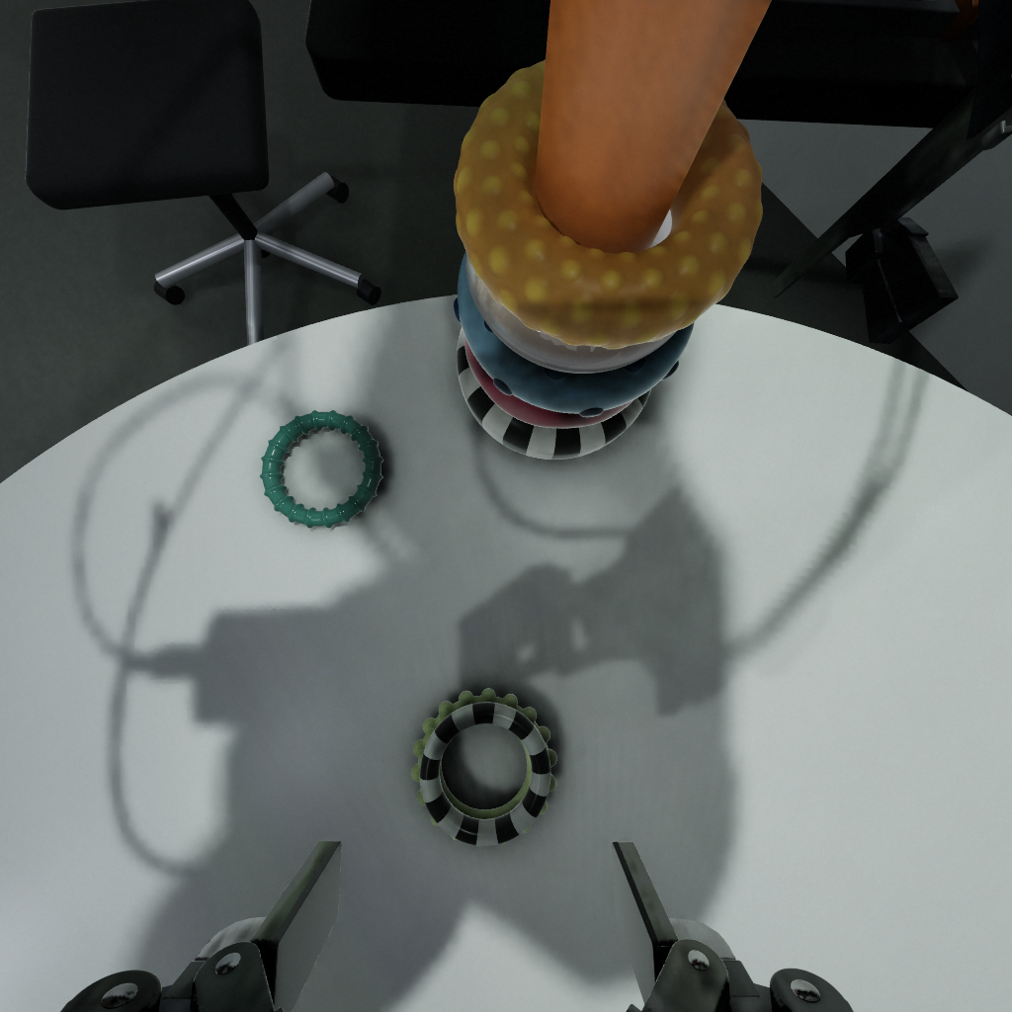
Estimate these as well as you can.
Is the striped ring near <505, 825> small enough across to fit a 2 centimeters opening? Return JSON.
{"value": false}
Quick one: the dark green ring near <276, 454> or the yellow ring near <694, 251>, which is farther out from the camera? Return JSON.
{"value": "dark green ring"}
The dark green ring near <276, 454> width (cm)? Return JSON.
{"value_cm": 6.0}
